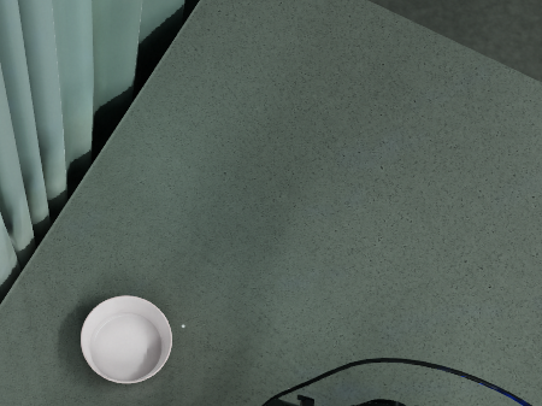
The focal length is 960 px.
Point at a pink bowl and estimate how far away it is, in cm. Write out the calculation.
Pixel: (123, 352)
Edge pixels: (80, 339), (172, 339)
Span in the image = 172 - 80 = 92 px
Actual span ≈ 12.3 cm
Distance = focal length × actual span / span in the image = 960 × 12.3 / 92 = 128.3 cm
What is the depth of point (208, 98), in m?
1.461
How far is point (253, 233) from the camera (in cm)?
139.2
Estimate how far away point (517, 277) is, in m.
1.378
